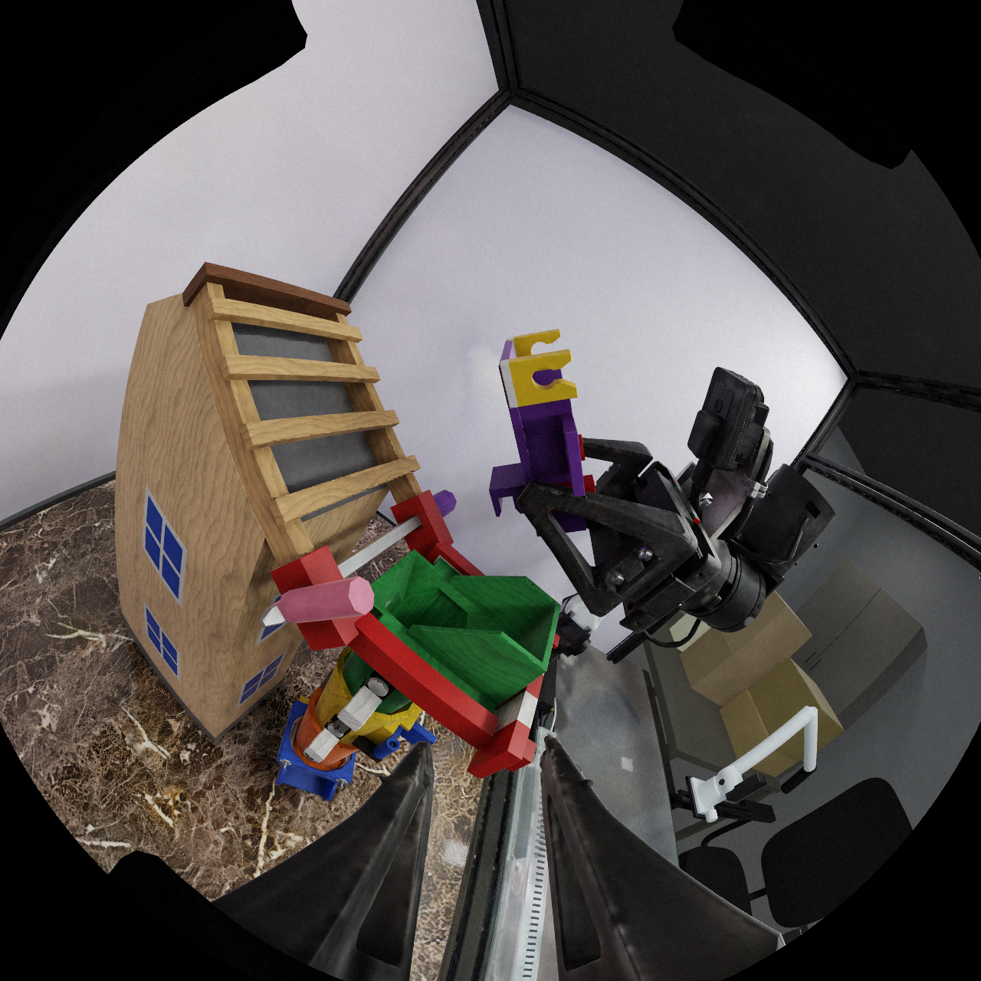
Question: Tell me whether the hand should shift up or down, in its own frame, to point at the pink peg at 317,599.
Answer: Up.

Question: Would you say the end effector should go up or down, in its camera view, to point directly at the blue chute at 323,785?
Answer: Down.

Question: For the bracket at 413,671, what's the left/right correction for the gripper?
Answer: Left 1.3 inches.

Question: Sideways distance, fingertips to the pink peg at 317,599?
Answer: Left 2.3 inches.

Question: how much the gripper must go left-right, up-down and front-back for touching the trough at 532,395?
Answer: Right 0.6 inches; up 3.6 inches; forward 3.4 inches.

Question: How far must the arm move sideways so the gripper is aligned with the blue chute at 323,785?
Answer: Left 6.6 inches.

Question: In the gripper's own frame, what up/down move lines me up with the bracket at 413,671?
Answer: Down 0.7 inches.

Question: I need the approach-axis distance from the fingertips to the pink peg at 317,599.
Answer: 1.4 inches.

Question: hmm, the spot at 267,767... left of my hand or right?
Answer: Left.

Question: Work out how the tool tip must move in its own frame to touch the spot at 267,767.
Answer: Left 9.3 inches; down 10.1 inches; forward 5.0 inches.

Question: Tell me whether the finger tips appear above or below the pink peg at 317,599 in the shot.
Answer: Below.

